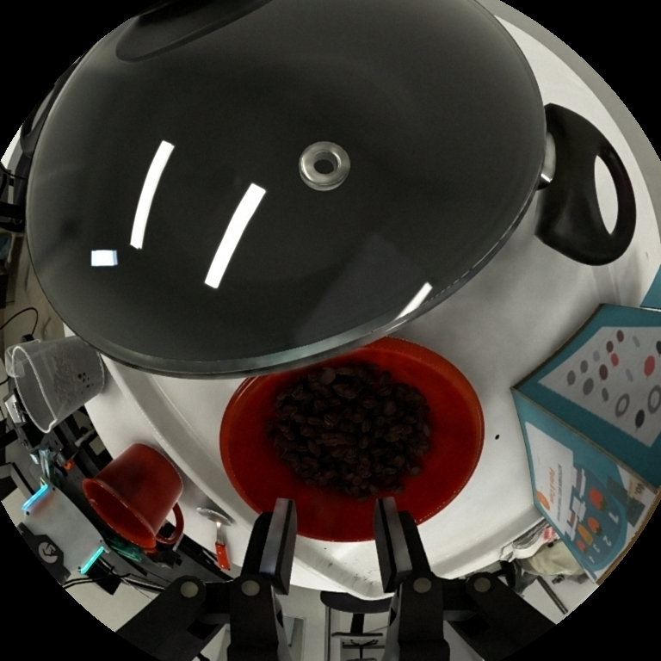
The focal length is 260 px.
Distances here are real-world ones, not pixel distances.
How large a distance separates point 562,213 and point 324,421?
0.174 metres

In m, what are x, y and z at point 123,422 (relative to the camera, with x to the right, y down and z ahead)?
(-0.224, 0.099, 0.201)

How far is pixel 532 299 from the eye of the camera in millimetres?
167

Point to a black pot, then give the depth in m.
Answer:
(574, 237), 0.061 m

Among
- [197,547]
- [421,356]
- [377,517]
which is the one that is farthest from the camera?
[197,547]

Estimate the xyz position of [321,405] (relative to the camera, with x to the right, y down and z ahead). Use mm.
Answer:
(-6, 49, 161)

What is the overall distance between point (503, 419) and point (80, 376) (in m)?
0.392

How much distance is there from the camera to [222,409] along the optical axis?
0.188m

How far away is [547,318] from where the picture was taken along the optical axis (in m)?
0.170

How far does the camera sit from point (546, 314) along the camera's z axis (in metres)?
0.170

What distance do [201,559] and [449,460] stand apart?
0.424 metres

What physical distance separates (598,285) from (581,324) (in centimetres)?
4.7

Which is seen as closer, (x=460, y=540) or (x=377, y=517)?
(x=377, y=517)

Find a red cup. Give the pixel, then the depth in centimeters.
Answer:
(128, 502), 13.2 centimeters

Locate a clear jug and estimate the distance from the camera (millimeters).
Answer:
(46,379), 110 millimeters

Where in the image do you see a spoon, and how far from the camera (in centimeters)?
(221, 520), 22.0 centimeters

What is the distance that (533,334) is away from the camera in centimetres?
17.3

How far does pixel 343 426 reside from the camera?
17.2cm

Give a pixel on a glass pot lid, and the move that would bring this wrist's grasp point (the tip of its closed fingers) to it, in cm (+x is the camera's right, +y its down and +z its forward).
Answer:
(213, 172), offset (-2.6, -10.8, -4.8)

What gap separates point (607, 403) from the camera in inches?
3.59

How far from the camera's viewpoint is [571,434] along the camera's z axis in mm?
104

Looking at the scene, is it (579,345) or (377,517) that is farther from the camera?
(579,345)
